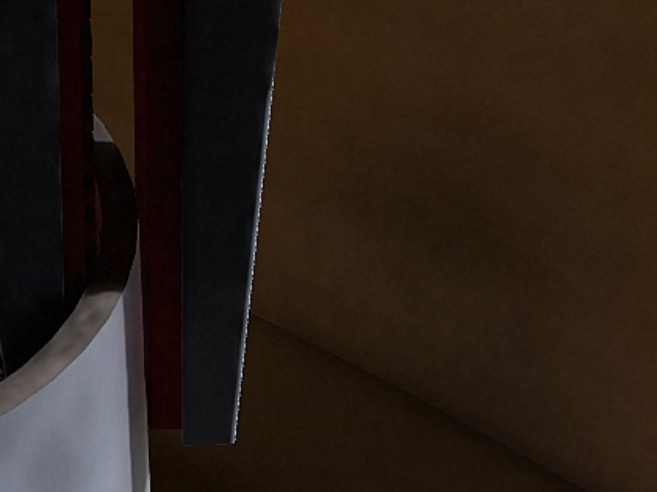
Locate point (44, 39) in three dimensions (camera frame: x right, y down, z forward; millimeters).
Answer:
(-24, -18, 351)

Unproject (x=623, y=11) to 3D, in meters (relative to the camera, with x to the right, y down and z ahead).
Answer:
(0.035, -0.028, 0.490)

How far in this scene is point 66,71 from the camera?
0.354 meters

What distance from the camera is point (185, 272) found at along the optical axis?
36.7cm

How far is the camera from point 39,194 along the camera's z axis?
36.0cm

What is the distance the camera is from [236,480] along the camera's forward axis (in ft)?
1.747

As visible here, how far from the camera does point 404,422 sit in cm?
54.3

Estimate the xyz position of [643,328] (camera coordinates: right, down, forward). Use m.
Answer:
(0.039, 0.010, 0.513)

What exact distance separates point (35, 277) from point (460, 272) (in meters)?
0.171

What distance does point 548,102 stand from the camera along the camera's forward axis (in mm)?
506

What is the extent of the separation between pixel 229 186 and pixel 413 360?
7.28 inches

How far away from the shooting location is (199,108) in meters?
0.357

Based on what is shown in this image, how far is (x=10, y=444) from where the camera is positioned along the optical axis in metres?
0.354

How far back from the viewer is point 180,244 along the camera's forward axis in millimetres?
366
